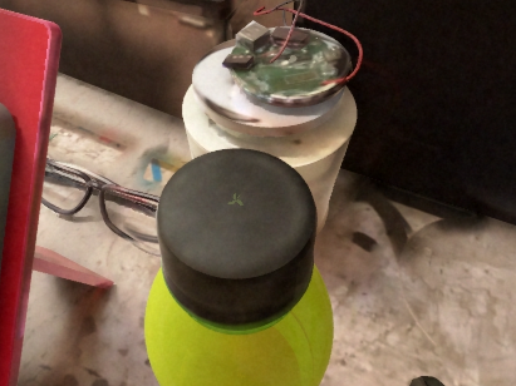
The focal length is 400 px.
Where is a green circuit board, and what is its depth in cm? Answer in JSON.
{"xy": [293, 80], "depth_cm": 19.3}
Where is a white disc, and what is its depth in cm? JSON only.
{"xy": [259, 123], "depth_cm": 18.7}
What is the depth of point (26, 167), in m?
0.132
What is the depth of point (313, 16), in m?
0.229
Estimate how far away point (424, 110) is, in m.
0.238
